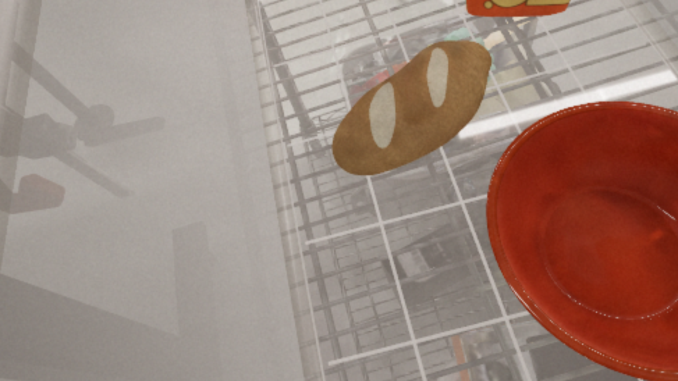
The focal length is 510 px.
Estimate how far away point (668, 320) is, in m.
0.294
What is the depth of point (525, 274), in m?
0.308
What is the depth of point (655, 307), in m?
0.303
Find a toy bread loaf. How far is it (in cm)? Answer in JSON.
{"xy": [444, 85], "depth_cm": 35.4}
